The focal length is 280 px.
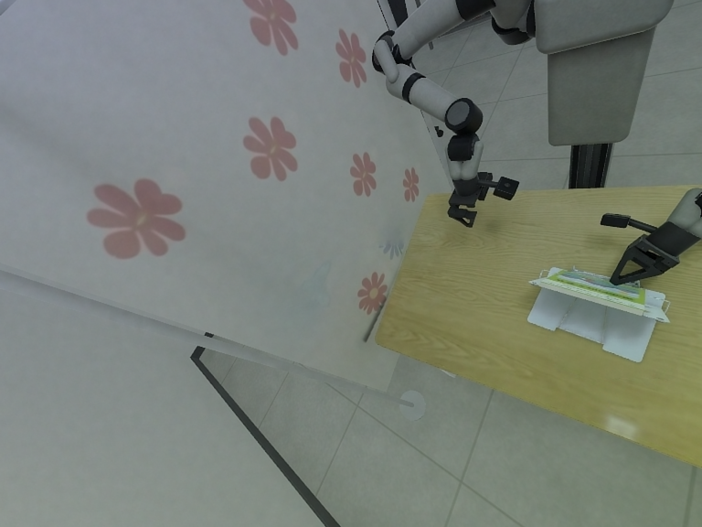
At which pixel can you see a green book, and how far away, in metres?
(610, 294), 0.532 metres

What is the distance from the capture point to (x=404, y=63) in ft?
2.31

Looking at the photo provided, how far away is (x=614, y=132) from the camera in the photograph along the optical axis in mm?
688

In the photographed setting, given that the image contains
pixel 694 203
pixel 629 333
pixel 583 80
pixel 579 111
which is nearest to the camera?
pixel 694 203

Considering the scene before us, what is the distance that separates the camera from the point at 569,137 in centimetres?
75.1

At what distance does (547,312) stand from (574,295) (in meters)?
0.18

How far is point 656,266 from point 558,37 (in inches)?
19.25

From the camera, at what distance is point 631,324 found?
59.1 cm

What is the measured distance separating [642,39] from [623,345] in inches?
23.49

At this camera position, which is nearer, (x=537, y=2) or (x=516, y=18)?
(x=537, y=2)

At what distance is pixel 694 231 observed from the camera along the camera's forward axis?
1.640ft

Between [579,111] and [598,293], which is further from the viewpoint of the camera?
[579,111]

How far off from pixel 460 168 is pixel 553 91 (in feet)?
1.01

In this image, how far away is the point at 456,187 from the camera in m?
0.67

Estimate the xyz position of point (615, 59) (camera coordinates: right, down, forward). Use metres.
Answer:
(0.539, -0.417, 0.568)

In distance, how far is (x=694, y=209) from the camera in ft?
1.66

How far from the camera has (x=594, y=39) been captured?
1.763 feet

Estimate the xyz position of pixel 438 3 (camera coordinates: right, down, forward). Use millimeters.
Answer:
(182, -541, 580)
